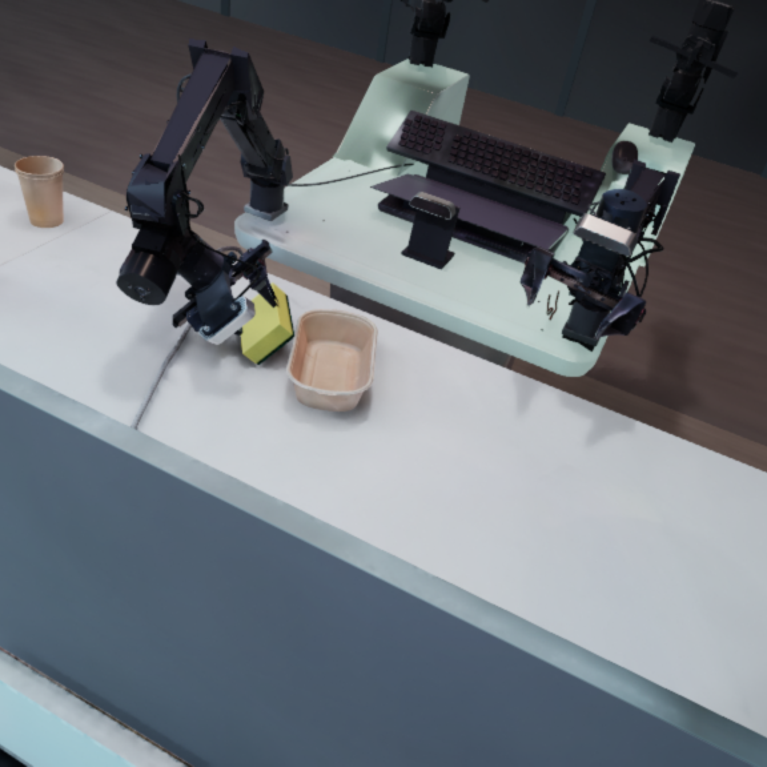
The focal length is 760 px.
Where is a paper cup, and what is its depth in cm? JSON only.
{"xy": [44, 209], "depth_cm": 124.0}
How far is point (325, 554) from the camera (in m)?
0.397
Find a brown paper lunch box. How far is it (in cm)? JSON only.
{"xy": [334, 354], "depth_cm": 110.3}
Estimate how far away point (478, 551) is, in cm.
85.9
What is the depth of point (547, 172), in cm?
155.5
